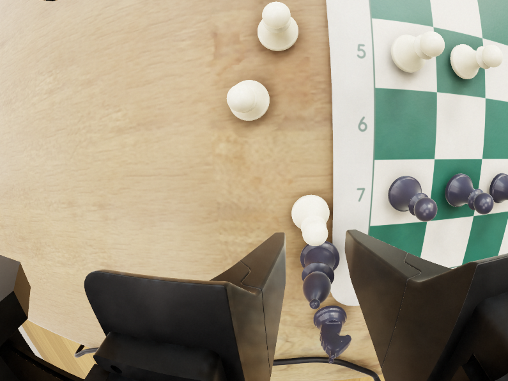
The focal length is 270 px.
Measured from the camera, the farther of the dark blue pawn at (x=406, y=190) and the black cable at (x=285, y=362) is the black cable.
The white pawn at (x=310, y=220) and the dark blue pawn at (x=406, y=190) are 53 mm apart.
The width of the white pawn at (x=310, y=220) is 19 mm.
